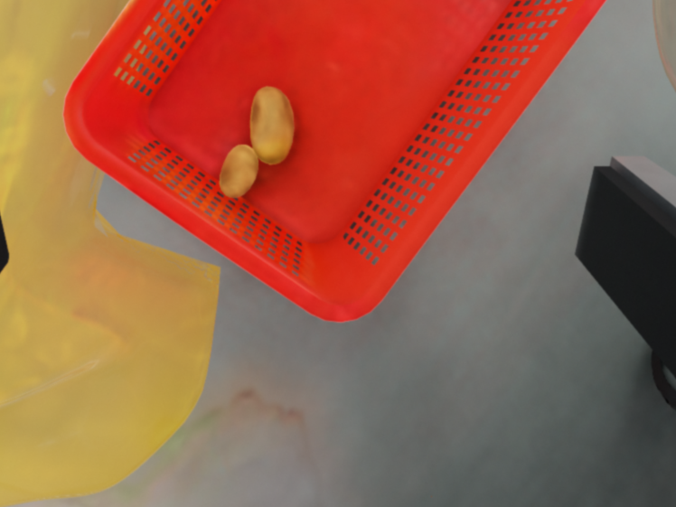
what depth is the red plastic basket at (351,57) at
=> That's 510 mm.
Is pixel (435,199) out past 210 mm from the camera?
=> Yep.
Could you estimate how far pixel (282,24) is from the camera?
=> It's 498 mm away.
Guess how far pixel (635,79) is from the lens.
=> I'd say 548 mm.
which is deeper pixel (324,306) or pixel (651,234)
=> Pixel (324,306), it's more distant.
Please estimate how far pixel (324,306) lies from the red plastic basket at (351,57).
=> 197 mm
